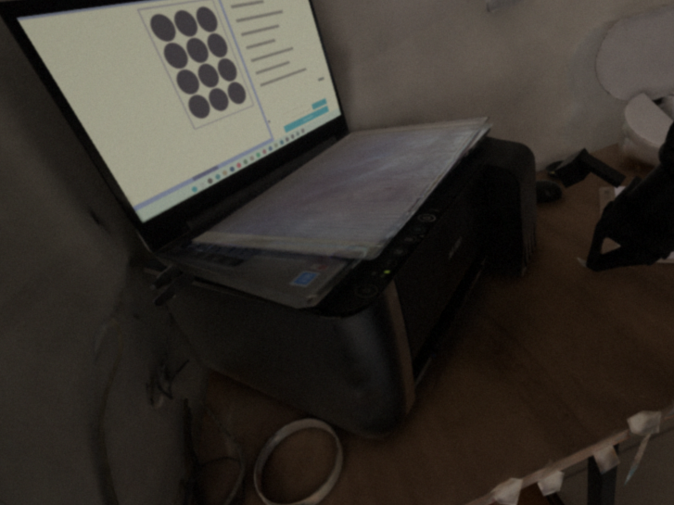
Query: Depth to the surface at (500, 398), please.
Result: It's about 37.9 cm away.
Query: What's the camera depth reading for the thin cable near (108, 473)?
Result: 31.3 cm, roughly.
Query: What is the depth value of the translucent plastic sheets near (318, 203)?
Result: Estimated at 40.8 cm.
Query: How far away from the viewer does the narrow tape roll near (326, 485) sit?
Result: It's 35.6 cm away.
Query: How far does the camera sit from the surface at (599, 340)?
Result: That's 39.6 cm.
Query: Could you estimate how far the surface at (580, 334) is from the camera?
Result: Its depth is about 40.9 cm.
